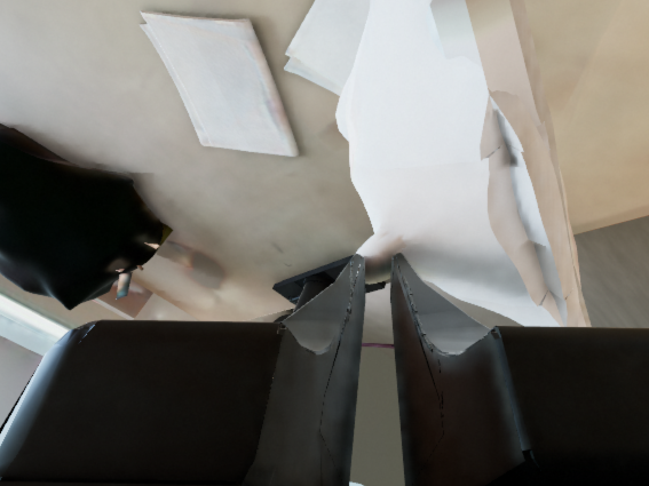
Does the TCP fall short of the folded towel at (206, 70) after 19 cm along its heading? yes
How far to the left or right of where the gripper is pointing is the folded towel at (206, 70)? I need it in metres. Approximately 0.175 m to the left.
